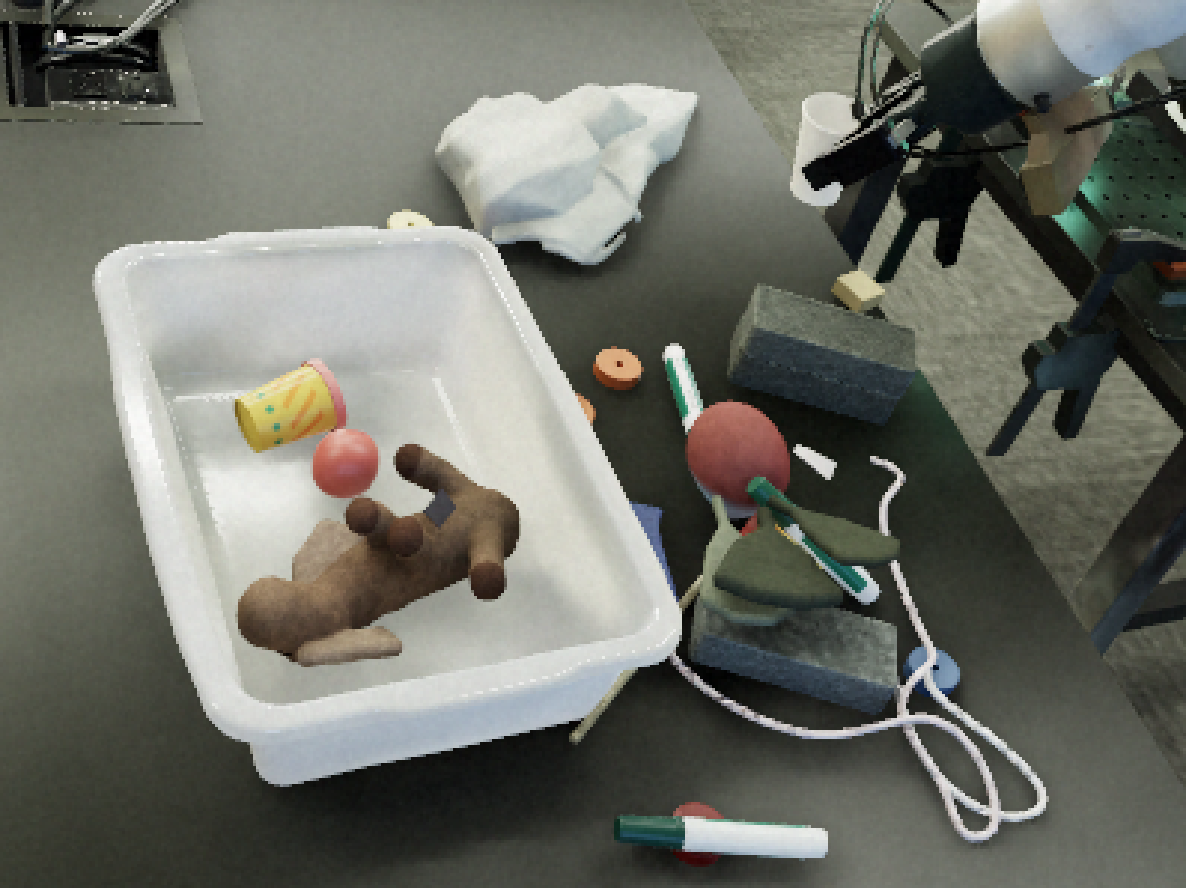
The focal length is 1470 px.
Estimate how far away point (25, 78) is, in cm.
121.5
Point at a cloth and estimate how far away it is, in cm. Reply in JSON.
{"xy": [579, 174], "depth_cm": 117.3}
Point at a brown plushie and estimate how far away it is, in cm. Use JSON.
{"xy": [439, 546], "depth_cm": 88.1}
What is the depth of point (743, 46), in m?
3.04
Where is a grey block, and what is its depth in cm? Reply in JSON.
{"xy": [815, 341], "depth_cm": 109.2}
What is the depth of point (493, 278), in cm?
98.2
